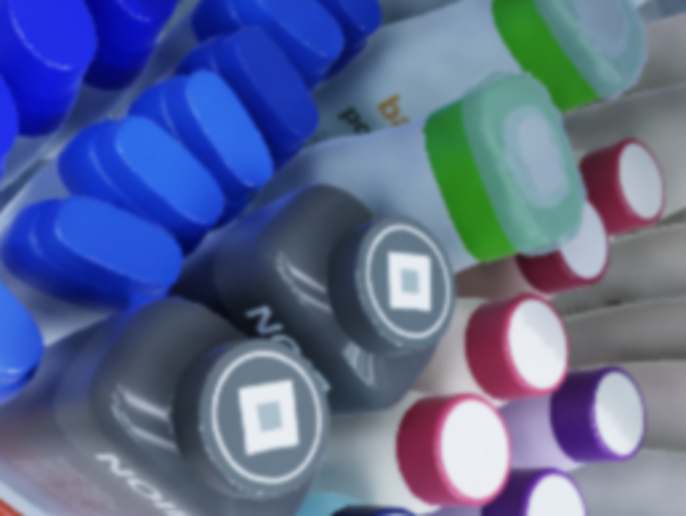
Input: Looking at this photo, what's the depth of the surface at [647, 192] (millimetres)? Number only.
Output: 342
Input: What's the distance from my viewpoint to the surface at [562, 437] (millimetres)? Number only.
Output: 299
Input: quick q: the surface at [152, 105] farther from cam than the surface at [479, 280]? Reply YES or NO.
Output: NO
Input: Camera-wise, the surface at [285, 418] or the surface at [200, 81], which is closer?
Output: surface at [285, 418]
